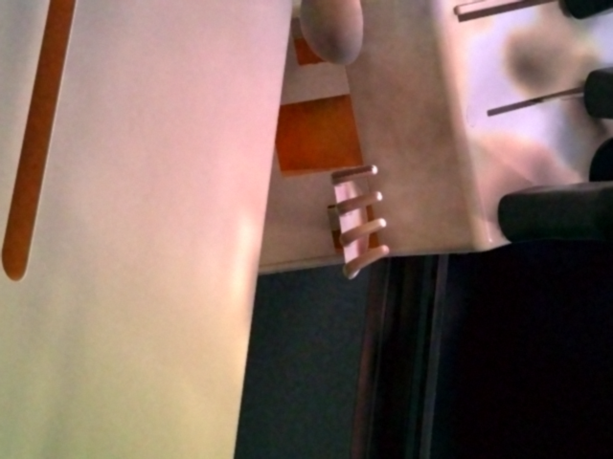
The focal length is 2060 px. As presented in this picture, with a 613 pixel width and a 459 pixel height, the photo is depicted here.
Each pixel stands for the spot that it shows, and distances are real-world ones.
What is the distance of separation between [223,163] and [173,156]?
0.061ft

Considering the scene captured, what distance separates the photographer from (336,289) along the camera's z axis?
67.5 centimetres

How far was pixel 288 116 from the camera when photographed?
1.853ft

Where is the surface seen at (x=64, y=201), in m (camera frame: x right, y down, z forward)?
(-0.040, -0.005, 0.337)

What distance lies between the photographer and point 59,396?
328 millimetres

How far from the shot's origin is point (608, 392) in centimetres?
66.4

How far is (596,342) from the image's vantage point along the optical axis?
0.675m

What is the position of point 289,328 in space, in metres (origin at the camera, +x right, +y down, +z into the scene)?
(-0.005, 0.031, 0.642)

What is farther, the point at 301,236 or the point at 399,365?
the point at 399,365

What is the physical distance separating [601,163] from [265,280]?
5.47 inches

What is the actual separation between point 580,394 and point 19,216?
36.8 centimetres

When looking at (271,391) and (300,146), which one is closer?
(300,146)

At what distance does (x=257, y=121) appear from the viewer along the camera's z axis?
40.1cm

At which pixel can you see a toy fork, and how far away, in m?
(353, 224), 0.523 m

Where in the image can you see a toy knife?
[540,217]

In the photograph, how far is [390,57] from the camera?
1.716ft

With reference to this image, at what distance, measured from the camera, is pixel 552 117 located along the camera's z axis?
0.525 metres

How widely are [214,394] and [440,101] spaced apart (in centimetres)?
16.1

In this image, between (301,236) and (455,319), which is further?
(455,319)
